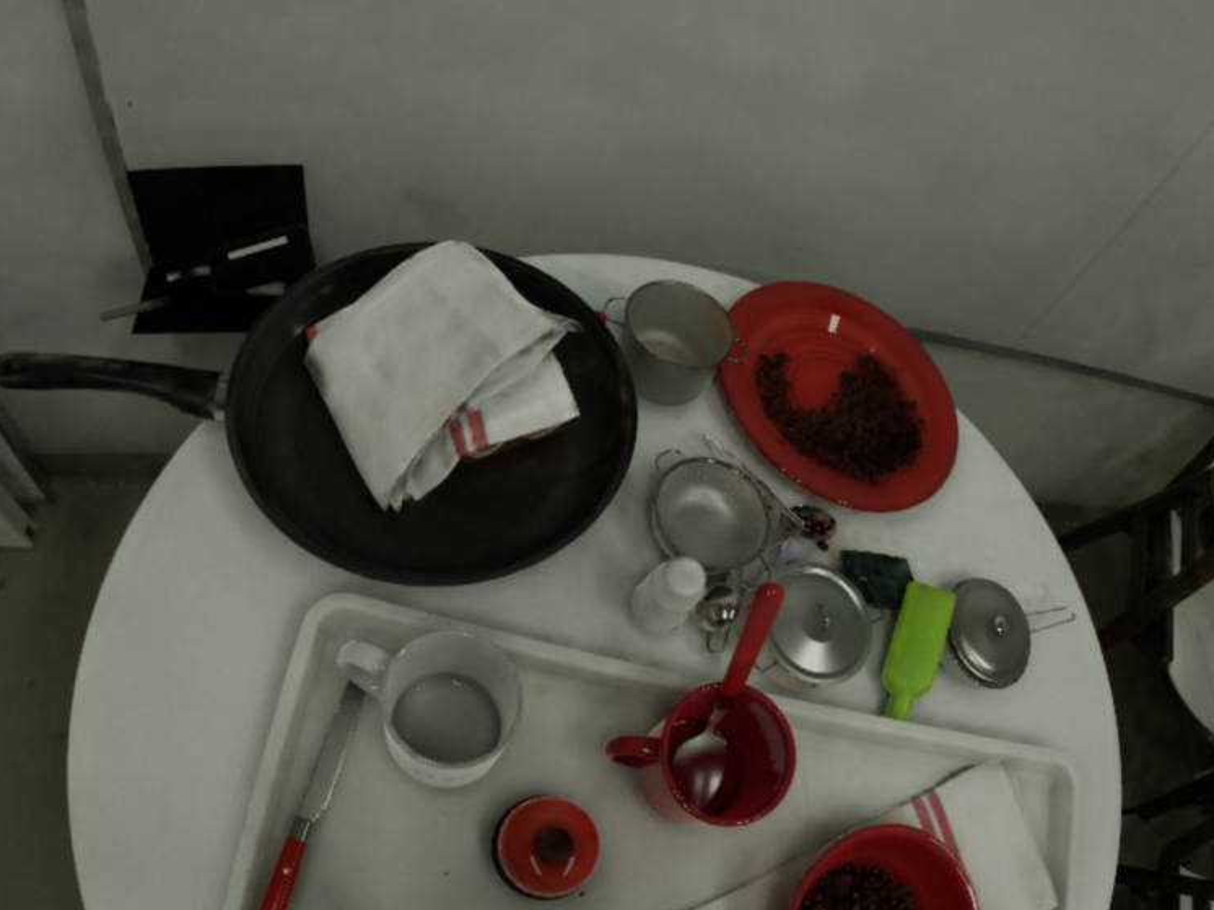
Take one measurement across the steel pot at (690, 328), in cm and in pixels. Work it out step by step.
True span ≈ 10.4 cm
Opposite edges: (653, 281), (701, 393)
Span in the image = √((701 - 653)² + (393 - 281)²) = 122 px
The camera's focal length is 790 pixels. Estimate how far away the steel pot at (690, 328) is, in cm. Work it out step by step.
Depth = focal length × true span / span in the image = 790 × 10.4 / 122 = 67.3 cm
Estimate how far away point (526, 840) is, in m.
0.466
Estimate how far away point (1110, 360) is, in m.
1.040
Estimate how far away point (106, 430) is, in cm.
116.0
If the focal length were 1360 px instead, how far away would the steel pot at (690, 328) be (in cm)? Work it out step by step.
Depth = focal length × true span / span in the image = 1360 × 10.4 / 122 = 115.9 cm
